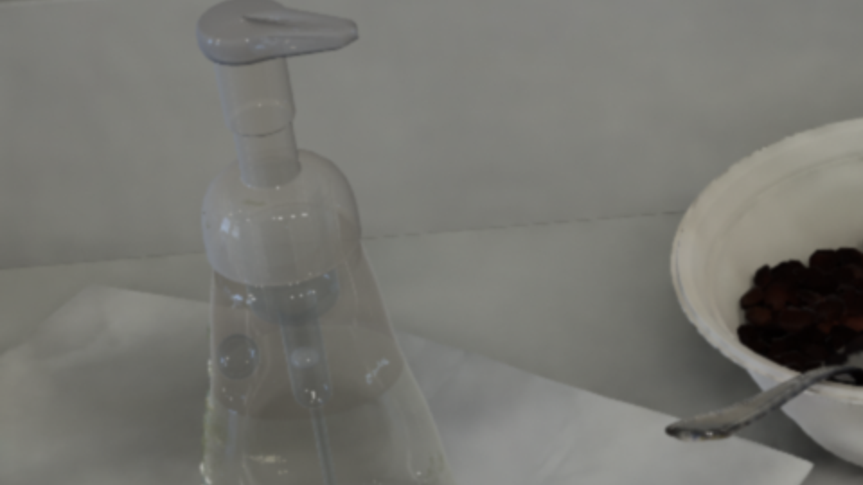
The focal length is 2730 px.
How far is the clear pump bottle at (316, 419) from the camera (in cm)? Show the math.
Physical span ≈ 6.6 cm
Endpoints: (201, 442), (424, 399)
Apparent span = √((424 - 201)² + (442 - 399)²) = 227 px
Distance from the camera = focal length · physical span / apparent span = 2730 · 6.6 / 227 = 79.4 cm
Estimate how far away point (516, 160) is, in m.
0.959
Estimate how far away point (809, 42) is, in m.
0.937
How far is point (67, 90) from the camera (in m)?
0.935
